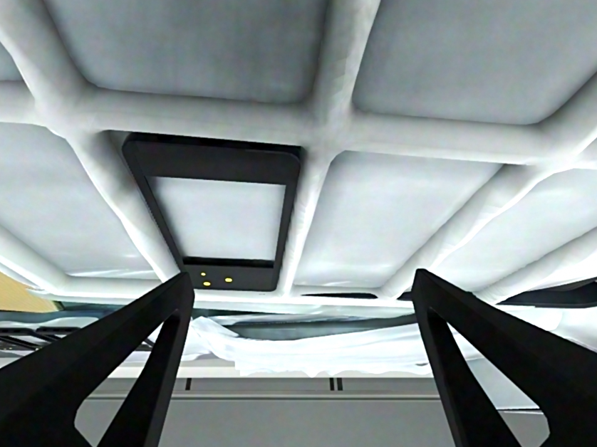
How far apart are the jaw tips and the surface at 53,203 in mm? Just the number.
147
How far apart are the jaw tips and the surface at 381,206 in mm? Just the number.
75
